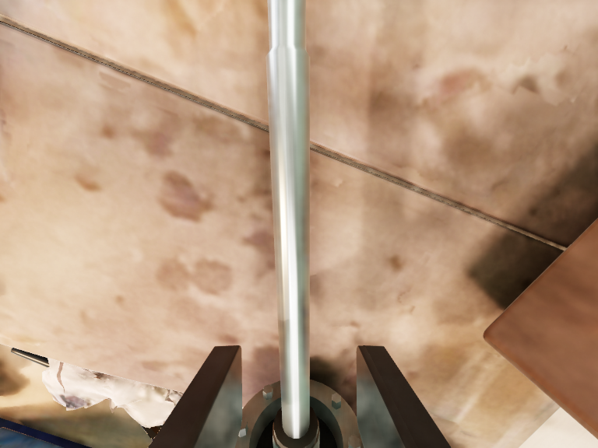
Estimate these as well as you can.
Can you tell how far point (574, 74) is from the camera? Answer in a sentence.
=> Point (574, 74) has a depth from the camera of 6.2 centimetres.
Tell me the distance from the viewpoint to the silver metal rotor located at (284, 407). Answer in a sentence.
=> The silver metal rotor located at (284, 407) has a depth from the camera of 6.3 centimetres.
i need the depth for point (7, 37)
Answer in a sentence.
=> Seen from the camera, point (7, 37) lies at a depth of 6.0 centimetres.
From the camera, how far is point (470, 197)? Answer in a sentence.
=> The distance between the lens and point (470, 197) is 7.1 centimetres.
